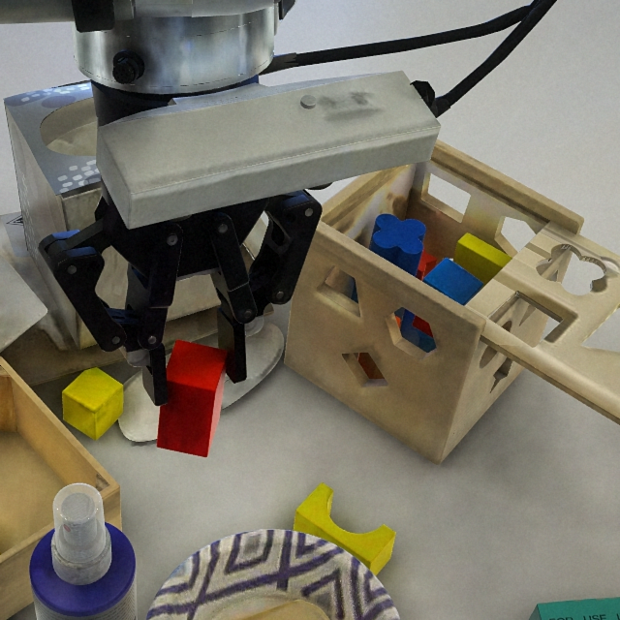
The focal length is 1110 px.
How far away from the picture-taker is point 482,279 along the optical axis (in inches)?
31.32

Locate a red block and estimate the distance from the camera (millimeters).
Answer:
[191, 377], 571 millimeters

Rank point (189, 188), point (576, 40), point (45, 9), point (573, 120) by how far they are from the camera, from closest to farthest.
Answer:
point (45, 9), point (189, 188), point (573, 120), point (576, 40)

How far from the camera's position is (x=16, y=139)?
2.365 ft

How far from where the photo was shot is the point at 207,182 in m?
0.410

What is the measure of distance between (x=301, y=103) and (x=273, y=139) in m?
0.024

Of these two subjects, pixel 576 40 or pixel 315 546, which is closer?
pixel 315 546

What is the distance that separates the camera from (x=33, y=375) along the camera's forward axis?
746 mm

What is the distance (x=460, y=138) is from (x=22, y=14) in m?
0.723

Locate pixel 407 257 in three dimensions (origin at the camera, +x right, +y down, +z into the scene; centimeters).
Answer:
(6.7, -3.6, 76.2)

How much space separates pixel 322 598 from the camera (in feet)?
2.228

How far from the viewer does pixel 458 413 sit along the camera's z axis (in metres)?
0.738

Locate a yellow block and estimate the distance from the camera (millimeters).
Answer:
[99, 396], 743 millimeters

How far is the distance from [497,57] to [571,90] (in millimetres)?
674

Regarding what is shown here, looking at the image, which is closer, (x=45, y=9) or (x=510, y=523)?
(x=45, y=9)

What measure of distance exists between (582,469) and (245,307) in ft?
1.098

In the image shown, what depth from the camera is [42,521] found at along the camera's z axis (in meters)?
0.705

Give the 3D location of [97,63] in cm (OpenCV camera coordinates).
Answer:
(-8.7, -10.1, 45.6)

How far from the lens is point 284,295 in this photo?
0.569 metres
